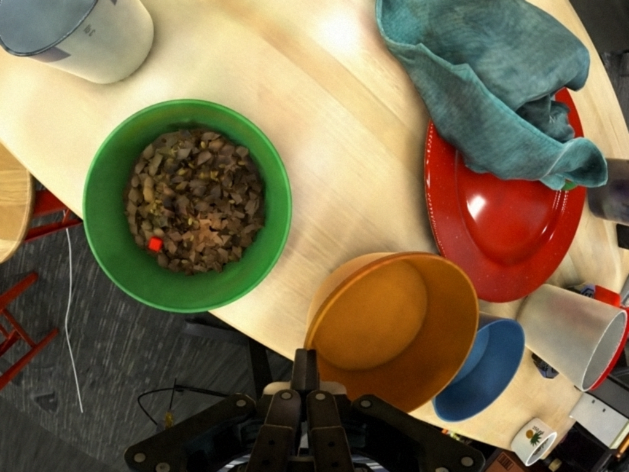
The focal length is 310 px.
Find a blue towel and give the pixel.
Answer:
(516, 133)

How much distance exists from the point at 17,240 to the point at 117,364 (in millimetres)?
997

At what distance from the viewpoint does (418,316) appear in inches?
9.03

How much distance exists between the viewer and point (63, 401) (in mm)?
1109

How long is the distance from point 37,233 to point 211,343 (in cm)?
83.9

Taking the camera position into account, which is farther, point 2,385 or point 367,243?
point 2,385

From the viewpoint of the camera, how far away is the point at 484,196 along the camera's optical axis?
0.258 metres

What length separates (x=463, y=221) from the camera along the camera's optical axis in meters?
0.247

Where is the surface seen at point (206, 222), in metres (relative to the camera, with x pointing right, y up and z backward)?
(-0.067, 0.009, -0.186)

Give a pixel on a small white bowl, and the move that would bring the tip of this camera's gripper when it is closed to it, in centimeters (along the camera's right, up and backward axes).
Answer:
(528, 440), offset (38.1, -28.8, -21.1)

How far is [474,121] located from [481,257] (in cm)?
13.1

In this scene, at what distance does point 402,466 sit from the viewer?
0.316 feet

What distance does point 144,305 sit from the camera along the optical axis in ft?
3.749

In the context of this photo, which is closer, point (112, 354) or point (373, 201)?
point (373, 201)

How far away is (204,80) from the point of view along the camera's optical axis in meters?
0.188

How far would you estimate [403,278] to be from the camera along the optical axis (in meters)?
0.219

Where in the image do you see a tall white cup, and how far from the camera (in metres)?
(571, 333), 0.232 metres

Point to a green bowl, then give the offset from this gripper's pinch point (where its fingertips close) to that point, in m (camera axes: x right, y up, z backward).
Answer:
(127, 141), offset (-0.105, 0.126, 0.010)

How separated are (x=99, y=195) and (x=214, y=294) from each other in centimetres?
9.2

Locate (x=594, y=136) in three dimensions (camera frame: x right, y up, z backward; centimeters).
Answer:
(39.5, 14.1, -30.0)

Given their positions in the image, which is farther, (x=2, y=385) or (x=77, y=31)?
(x=2, y=385)
